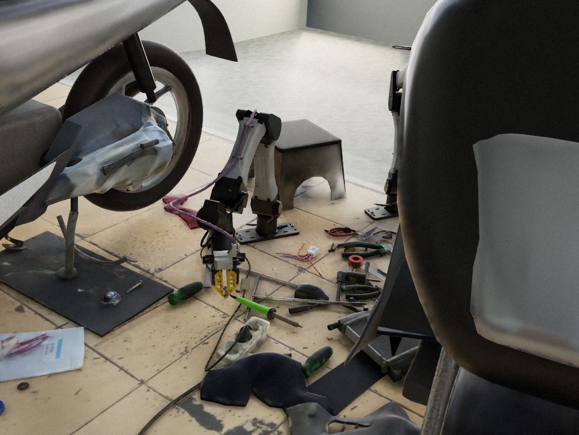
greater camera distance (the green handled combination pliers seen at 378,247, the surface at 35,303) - The green handled combination pliers seen at 378,247
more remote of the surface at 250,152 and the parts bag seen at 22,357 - The surface at 250,152
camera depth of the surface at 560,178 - 0.51 metres
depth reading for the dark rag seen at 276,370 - 1.35 metres
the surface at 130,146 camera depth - 1.62 metres
